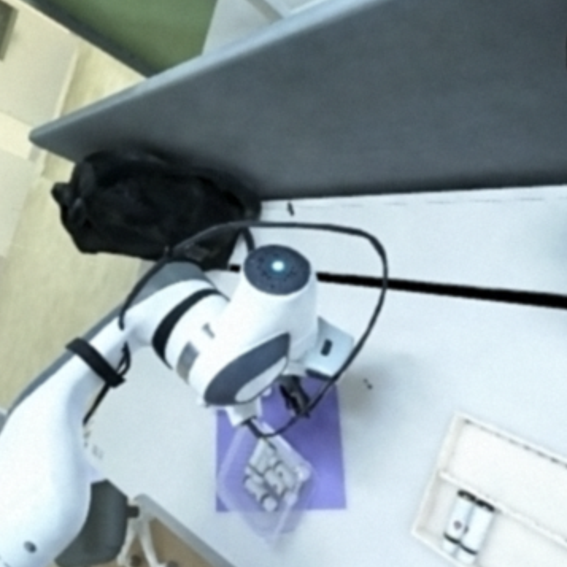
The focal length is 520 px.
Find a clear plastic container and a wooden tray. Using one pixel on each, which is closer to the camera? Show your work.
Clear plastic container: at (248, 482), depth ≈ 90.4 cm
Wooden tray: at (555, 523), depth ≈ 61.4 cm
Compare the depths: 61.4 < 90.4
Closer: wooden tray
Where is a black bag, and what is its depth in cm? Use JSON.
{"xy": [169, 197], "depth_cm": 102.7}
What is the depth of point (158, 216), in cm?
103.8
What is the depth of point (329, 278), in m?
1.12
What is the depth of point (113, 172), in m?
0.99
